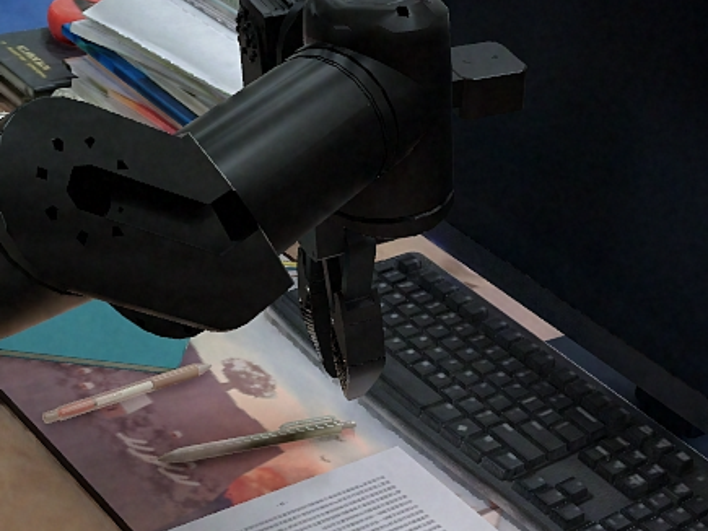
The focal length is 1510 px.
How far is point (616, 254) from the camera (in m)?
1.075
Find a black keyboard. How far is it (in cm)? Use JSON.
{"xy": [533, 438], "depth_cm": 107.5}
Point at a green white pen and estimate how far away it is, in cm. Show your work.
Pixel: (337, 427)
Edge pixels: (159, 456), (354, 420)
Apparent span = sqrt((354 - 159)^2 + (456 - 420)^2) = 198 px
Real span ≈ 14.2 cm
Distance = focal length * real span / apparent span = 1510 * 14.2 / 198 = 108.3 cm
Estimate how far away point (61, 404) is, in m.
1.078
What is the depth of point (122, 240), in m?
0.577
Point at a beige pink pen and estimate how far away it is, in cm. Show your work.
Pixel: (116, 394)
Edge pixels: (42, 419), (211, 365)
Apparent span = sqrt((211 - 42)^2 + (419 - 365)^2) = 177 px
Real span ≈ 13.4 cm
Distance = focal length * real span / apparent span = 1510 * 13.4 / 177 = 114.3 cm
